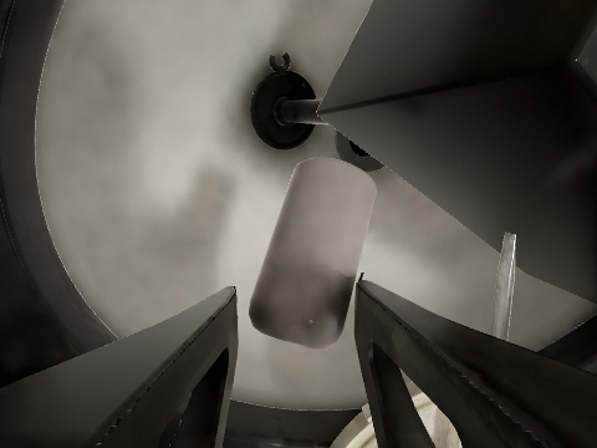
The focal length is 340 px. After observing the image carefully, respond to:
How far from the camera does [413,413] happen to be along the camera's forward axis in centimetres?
7.6

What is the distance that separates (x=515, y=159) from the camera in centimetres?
8.5

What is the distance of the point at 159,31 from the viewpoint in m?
0.17

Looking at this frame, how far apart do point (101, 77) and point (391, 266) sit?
0.20 metres

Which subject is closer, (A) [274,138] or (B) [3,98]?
(B) [3,98]

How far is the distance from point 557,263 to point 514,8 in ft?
0.34

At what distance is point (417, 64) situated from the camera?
0.280 feet

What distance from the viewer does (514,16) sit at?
6.6 cm

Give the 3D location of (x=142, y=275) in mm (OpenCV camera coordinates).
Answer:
(-80, 27, 172)

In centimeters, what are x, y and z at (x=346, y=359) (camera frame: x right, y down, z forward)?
(2.7, 7.5, 18.9)

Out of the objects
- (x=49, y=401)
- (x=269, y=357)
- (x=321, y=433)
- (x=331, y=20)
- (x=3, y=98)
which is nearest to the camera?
(x=49, y=401)

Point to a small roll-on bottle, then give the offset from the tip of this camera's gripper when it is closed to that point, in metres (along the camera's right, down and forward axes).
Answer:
(316, 227), offset (0.006, -0.022, -0.004)

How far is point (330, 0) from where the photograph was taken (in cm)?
21.7

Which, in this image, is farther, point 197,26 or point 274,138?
point 274,138

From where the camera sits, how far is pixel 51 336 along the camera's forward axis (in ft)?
0.36

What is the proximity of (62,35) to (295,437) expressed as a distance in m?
0.18

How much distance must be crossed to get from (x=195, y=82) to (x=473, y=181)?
6.44 inches

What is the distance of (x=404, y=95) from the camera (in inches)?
3.35
